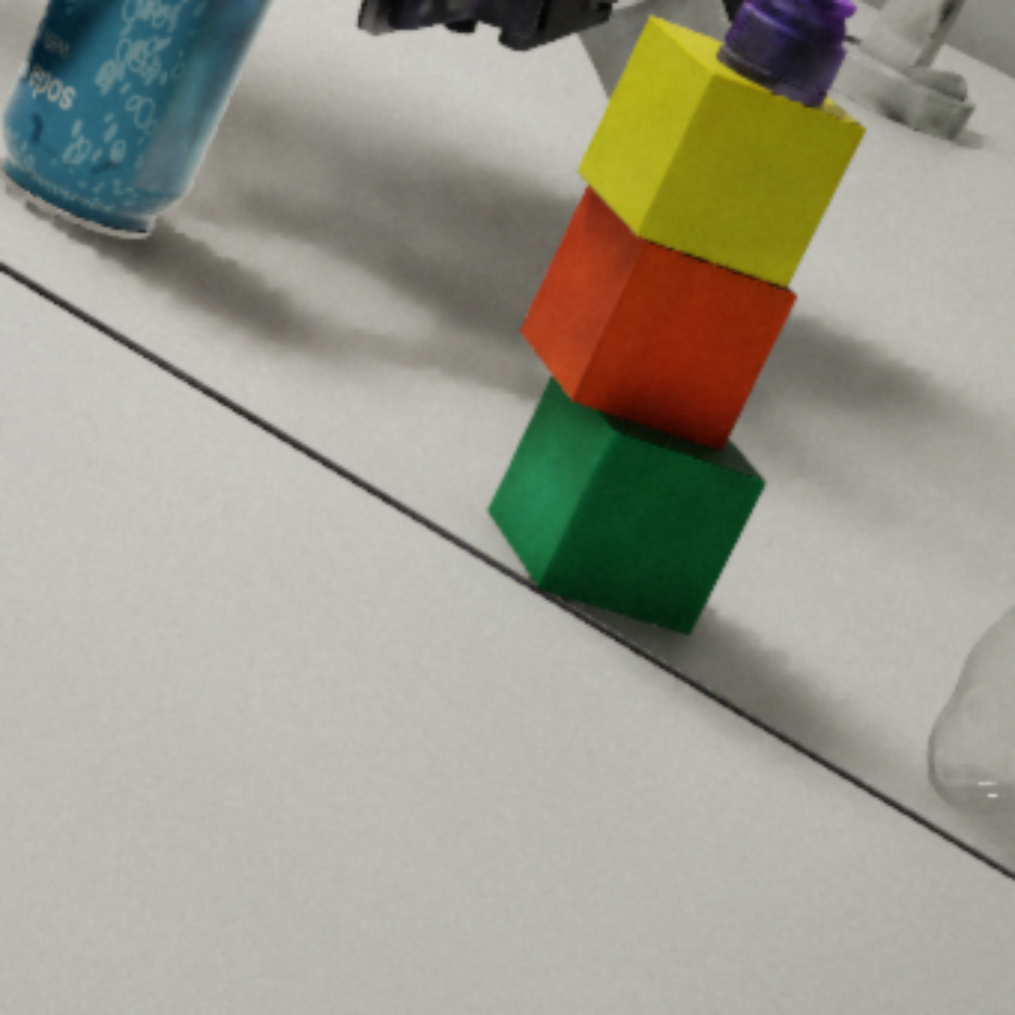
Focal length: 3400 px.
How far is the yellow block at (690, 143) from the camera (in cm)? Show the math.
True span ~ 6.7 cm
Edges: (609, 103), (825, 211)
Span in pixels = sqrt((825 - 609)**2 + (211 - 103)**2) = 241 px
Depth = focal length * true span / span in pixels = 3400 * 6.7 / 241 = 94.5 cm
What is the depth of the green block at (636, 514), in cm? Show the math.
True span ~ 6.9 cm
Edges: (507, 469), (732, 549)
Span in pixels = sqrt((732 - 507)**2 + (549 - 469)**2) = 239 px
Depth = focal length * true span / span in pixels = 3400 * 6.9 / 239 = 98.2 cm
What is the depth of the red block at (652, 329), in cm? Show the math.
True span ~ 6.6 cm
Edges: (546, 276), (754, 380)
Span in pixels = sqrt((754 - 546)**2 + (380 - 276)**2) = 233 px
Depth = focal length * true span / span in pixels = 3400 * 6.6 / 233 = 96.3 cm
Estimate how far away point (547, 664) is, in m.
0.883
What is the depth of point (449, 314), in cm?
116.2
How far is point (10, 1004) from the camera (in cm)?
60.5
